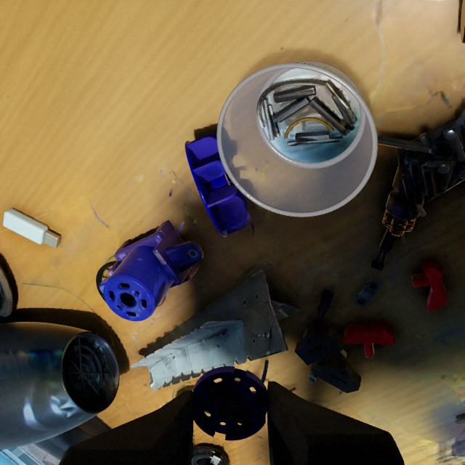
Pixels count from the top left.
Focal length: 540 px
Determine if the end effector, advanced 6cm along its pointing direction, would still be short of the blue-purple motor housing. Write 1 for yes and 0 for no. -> 1
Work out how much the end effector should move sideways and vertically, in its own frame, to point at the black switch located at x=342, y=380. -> right by 6.4cm / down by 5.4cm
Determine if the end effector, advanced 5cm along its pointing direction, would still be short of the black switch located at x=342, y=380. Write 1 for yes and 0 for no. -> 1
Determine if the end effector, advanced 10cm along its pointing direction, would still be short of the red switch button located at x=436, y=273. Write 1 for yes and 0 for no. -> 0
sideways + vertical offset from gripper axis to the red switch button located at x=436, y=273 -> right by 9.8cm / up by 2.3cm
